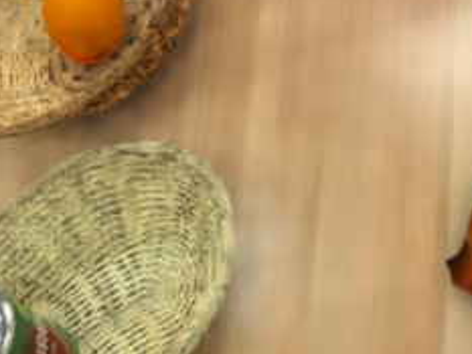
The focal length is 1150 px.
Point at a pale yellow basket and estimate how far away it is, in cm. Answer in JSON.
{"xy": [221, 249], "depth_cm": 67.6}
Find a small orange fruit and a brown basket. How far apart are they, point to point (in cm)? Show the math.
Small orange fruit: pixel (84, 13), depth ~ 77.0 cm
Brown basket: pixel (146, 49), depth ~ 72.1 cm
Gap across the image ~ 5.5 cm
Depth gap = 77.0 - 72.1 = 4.9 cm
Distance = sqrt(gap across the image**2 + depth gap**2) = sqrt(5.5**2 + 4.9**2) = 7.4 cm
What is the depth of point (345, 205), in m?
0.68
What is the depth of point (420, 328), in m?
0.63
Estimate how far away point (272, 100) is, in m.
0.74
